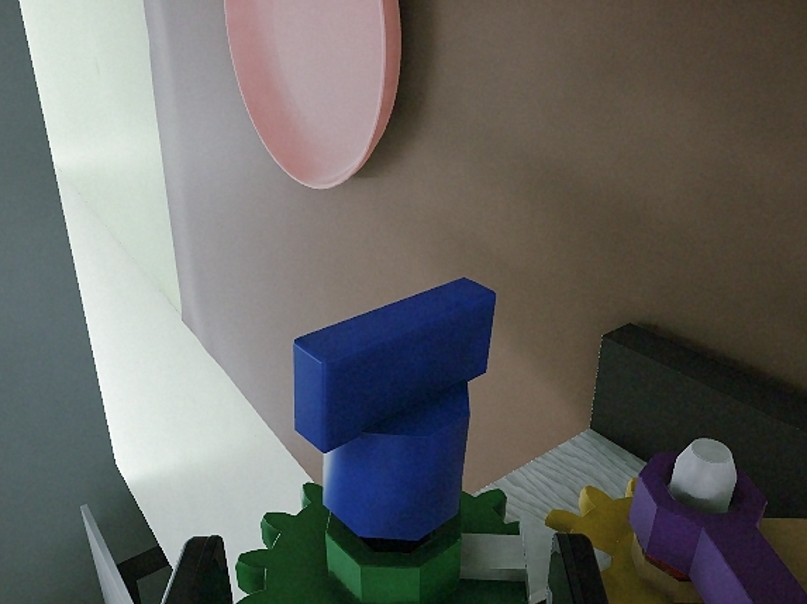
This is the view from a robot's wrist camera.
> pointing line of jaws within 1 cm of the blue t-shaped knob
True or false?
False.
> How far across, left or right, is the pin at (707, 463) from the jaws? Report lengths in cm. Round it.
Right 7 cm.
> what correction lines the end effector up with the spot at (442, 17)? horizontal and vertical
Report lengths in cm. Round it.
Right 2 cm; up 8 cm.
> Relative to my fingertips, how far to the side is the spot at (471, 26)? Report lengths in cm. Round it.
Right 3 cm.
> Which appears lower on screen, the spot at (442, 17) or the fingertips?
The fingertips.
